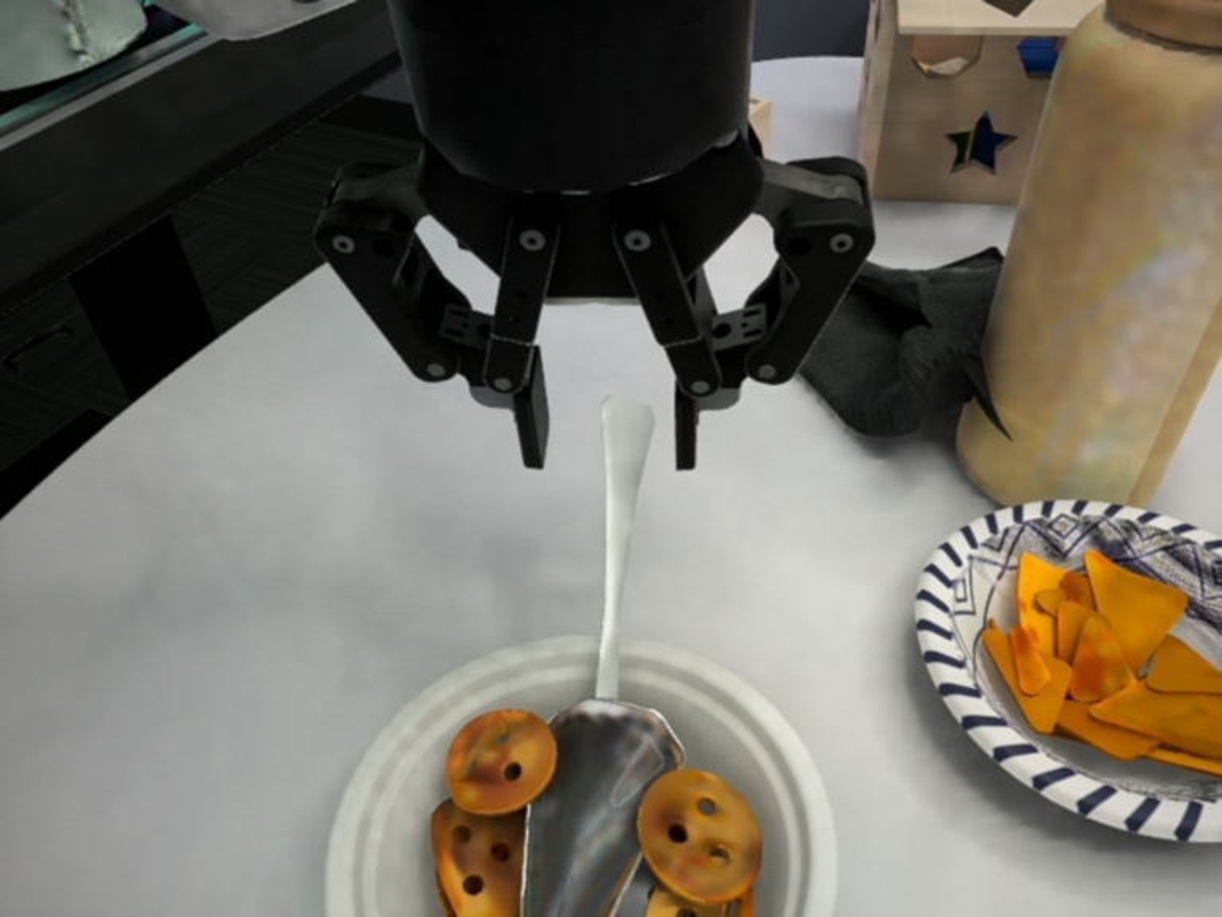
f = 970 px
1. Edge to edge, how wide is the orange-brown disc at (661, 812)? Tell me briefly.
Roughly 40mm.
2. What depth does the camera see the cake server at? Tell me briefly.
Looks like 313mm.
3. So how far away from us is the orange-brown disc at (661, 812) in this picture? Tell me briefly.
I'd say 293mm.
